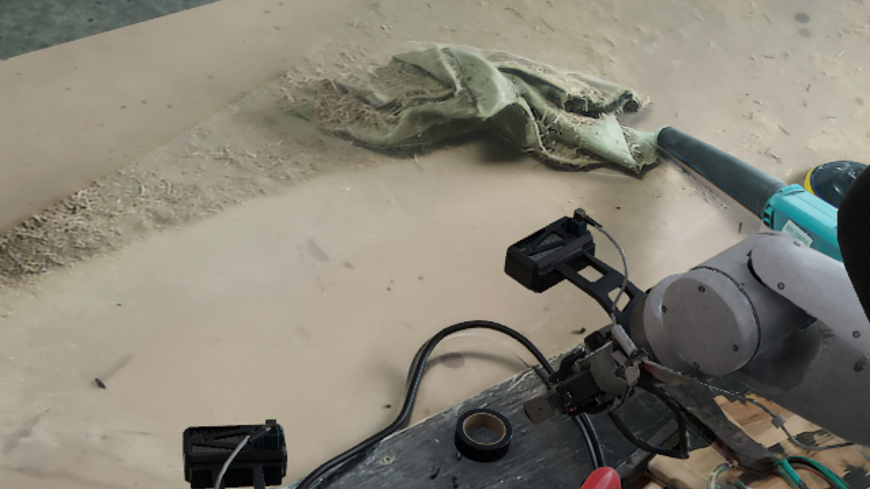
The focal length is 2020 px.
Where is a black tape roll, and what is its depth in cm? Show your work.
Location: (466, 421)
Opposite edges: (454, 435), (511, 435)
Apparent size = 511 - 454 = 57 px
Real size: about 4.8 cm
Depth = focal length * real size / apparent size = 2020 * 4.8 / 57 = 170.1 cm
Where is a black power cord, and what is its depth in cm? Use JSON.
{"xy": [356, 448], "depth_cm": 168.5}
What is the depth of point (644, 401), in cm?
178.5
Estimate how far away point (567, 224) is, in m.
1.549
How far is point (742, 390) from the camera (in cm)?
181.3
